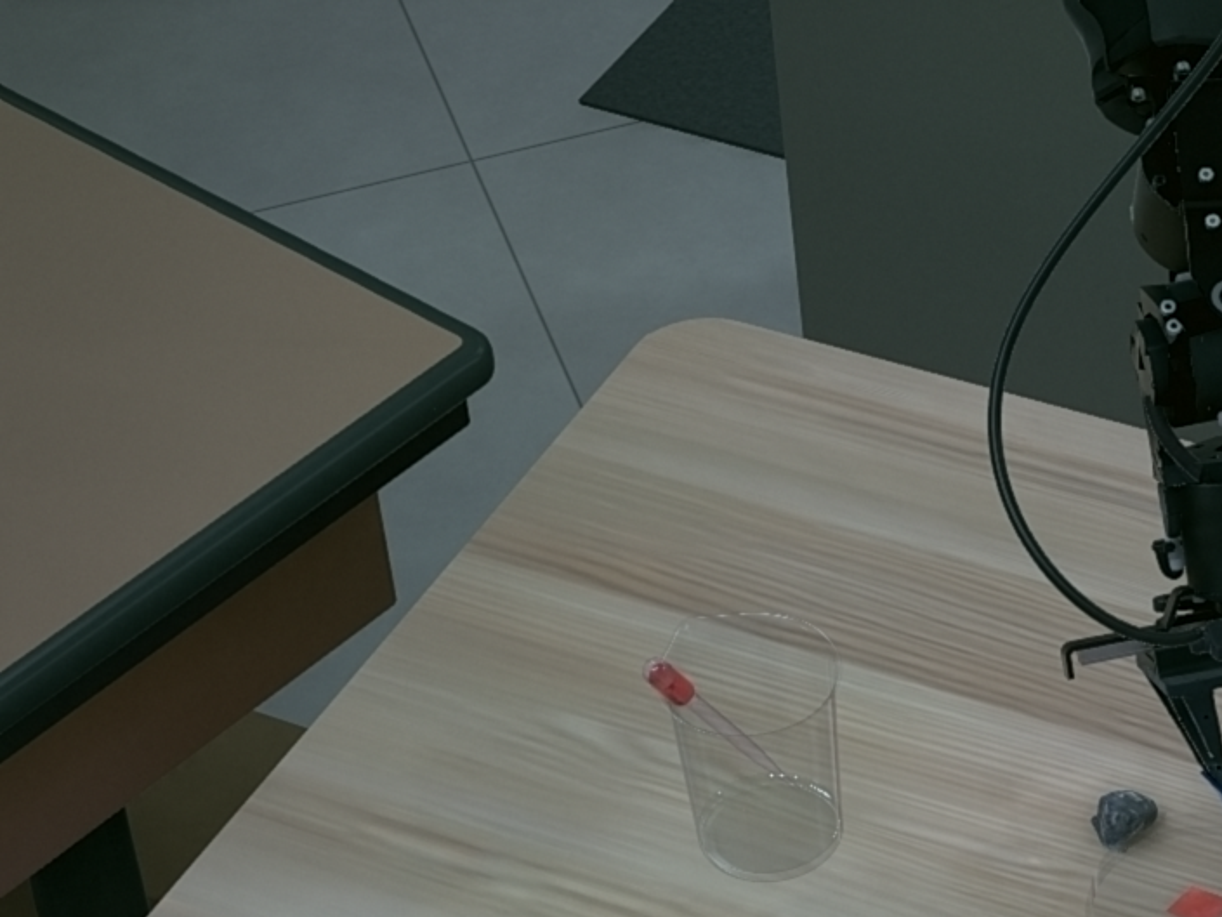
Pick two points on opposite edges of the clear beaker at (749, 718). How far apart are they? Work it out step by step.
Real span ~ 11.4 cm
Edge pixels: (749, 611), (749, 881)
Span in pixels = 881 - 611 = 270 px
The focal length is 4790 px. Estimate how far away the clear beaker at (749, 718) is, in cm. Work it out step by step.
Distance = focal length * real span / span in pixels = 4790 * 11.4 / 270 = 202.2 cm
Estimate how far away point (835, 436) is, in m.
2.248
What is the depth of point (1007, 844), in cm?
203.8
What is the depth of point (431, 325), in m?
2.293
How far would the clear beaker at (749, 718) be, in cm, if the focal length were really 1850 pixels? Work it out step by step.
Distance = focal length * real span / span in pixels = 1850 * 11.4 / 270 = 78.1 cm
